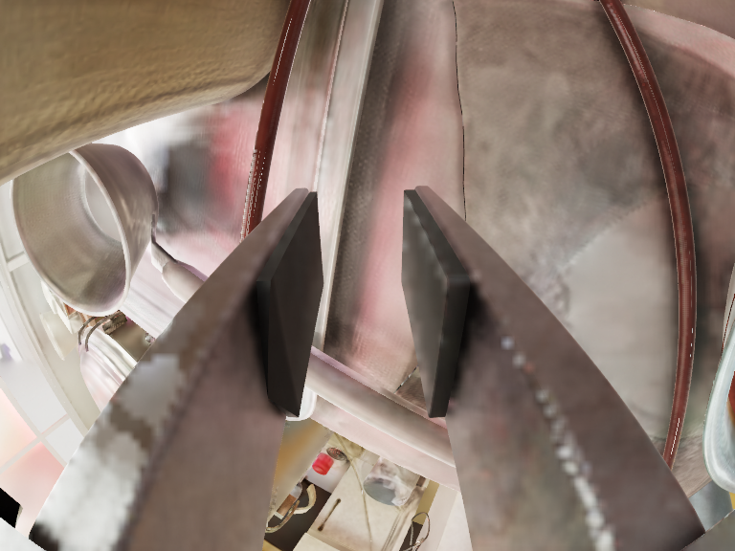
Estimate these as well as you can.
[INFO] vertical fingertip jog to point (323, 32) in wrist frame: up by 0.072 m
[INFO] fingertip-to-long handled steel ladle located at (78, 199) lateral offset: left by 0.230 m
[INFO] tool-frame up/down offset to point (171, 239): down by 0.042 m
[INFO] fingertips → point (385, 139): 0.058 m
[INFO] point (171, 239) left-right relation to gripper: left
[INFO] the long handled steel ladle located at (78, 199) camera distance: 0.197 m
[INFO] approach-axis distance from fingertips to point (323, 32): 0.062 m
